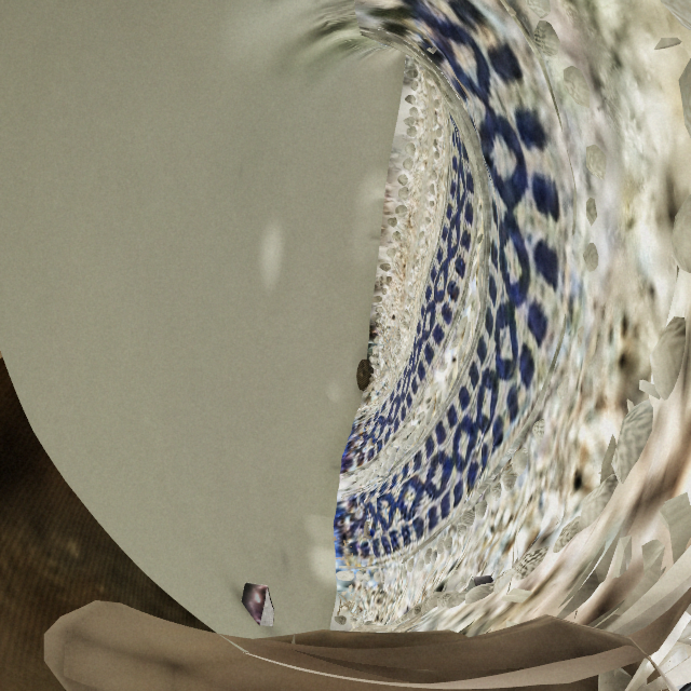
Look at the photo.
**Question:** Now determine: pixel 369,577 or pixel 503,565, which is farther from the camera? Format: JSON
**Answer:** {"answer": "pixel 369,577"}

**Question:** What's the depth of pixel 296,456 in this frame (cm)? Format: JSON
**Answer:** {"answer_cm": 37.2}

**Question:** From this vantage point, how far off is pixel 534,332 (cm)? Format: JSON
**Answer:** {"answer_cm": 11.5}

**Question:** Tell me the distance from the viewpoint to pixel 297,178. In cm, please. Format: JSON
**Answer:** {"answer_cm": 26.9}

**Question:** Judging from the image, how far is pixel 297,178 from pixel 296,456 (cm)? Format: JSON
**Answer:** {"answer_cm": 28.7}

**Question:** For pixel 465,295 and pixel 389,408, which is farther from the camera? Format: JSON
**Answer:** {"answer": "pixel 389,408"}

